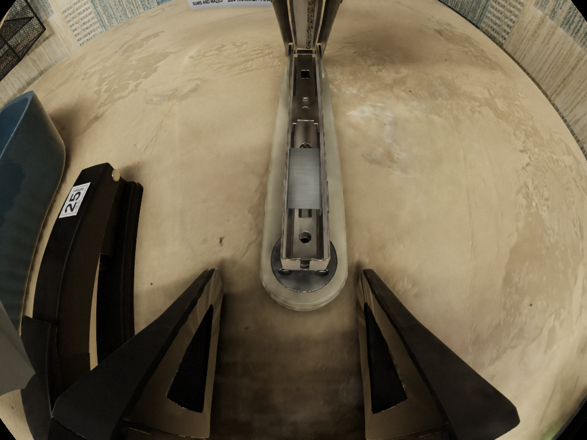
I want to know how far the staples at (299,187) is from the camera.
0.090 meters

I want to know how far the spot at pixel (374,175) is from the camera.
0.123 meters

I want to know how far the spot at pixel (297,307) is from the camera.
0.094 meters

